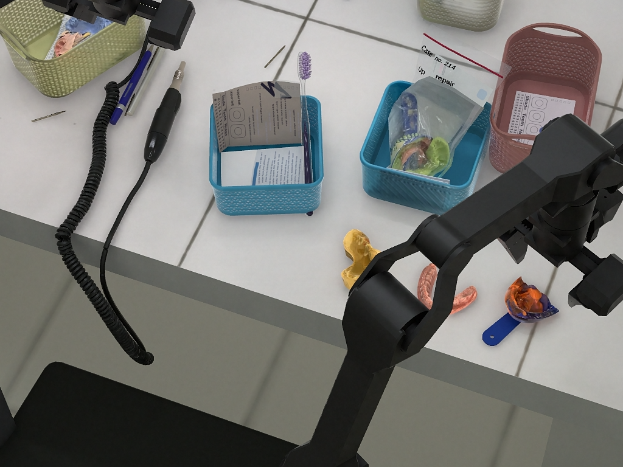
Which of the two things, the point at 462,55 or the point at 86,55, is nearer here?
the point at 462,55

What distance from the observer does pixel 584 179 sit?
4.822ft

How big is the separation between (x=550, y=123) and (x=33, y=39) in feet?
2.905

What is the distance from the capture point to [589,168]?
1.457m

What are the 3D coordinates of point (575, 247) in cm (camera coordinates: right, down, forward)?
(28.1, 1.5, 159.9)

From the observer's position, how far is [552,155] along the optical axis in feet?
4.803

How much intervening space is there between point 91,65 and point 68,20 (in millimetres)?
96

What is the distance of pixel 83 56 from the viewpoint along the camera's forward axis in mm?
2010

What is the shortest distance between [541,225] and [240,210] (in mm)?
476

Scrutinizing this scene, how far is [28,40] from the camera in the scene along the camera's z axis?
210.0 centimetres

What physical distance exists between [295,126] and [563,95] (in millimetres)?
367

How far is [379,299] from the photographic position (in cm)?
141.5

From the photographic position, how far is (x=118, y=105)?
2.023 metres

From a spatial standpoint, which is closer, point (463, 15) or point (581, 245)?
point (581, 245)

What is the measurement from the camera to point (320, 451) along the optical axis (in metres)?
1.555

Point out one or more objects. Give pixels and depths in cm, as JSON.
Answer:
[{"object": "paper form", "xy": [262, 113], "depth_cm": 196.3}, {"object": "black dental handpiece", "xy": [157, 125], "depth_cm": 198.2}, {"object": "blue basket", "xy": [242, 202], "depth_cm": 190.3}, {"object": "black coiled cord", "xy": [91, 292], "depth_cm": 191.8}, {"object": "pink basket", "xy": [557, 65], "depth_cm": 202.0}, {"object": "clear plastic bag", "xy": [442, 66], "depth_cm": 189.1}]

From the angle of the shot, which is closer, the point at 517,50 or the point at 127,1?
the point at 127,1

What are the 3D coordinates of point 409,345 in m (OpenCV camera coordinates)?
(0.092, 0.104, 1.407)
